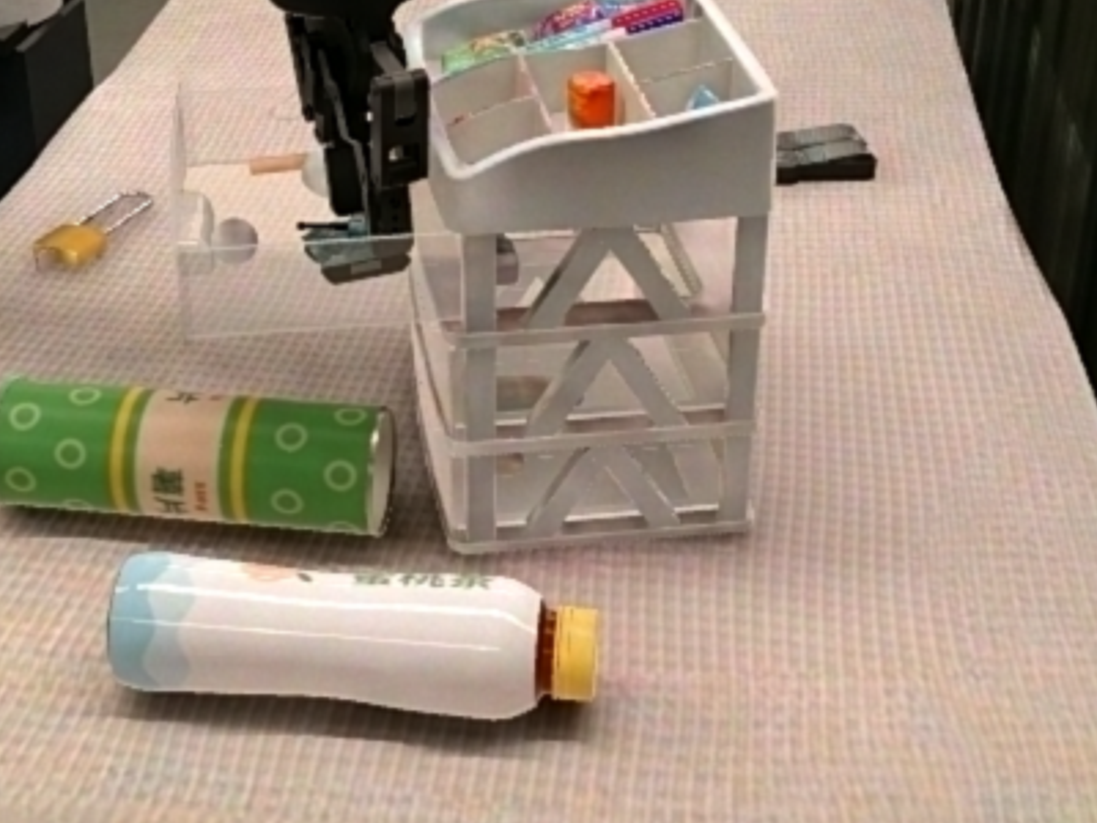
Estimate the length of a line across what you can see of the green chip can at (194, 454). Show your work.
True size ≈ 6.4 cm
Edges: (189, 518), (199, 392)
Size in pixels = sqrt((199 - 189)^2 + (518 - 392)^2) = 126 px
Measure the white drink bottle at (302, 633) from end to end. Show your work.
True size ≈ 19.8 cm
Edges: (106, 619), (553, 652)
Size in pixels = sqrt((553 - 106)^2 + (652 - 619)^2) = 448 px
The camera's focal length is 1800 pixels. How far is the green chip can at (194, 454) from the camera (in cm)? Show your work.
Depth = focal length * true size / size in pixels = 1800 * 6.4 / 126 = 91.4 cm
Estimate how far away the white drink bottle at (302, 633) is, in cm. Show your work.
Depth = focal length * true size / size in pixels = 1800 * 19.8 / 448 = 79.6 cm
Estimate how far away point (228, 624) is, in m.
0.795
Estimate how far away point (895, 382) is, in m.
1.065
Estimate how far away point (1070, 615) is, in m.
0.874
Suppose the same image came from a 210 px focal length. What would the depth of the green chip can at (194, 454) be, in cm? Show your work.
Depth = focal length * true size / size in pixels = 210 * 6.4 / 126 = 10.7 cm
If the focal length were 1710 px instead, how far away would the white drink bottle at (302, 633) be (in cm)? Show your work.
Depth = focal length * true size / size in pixels = 1710 * 19.8 / 448 = 75.6 cm
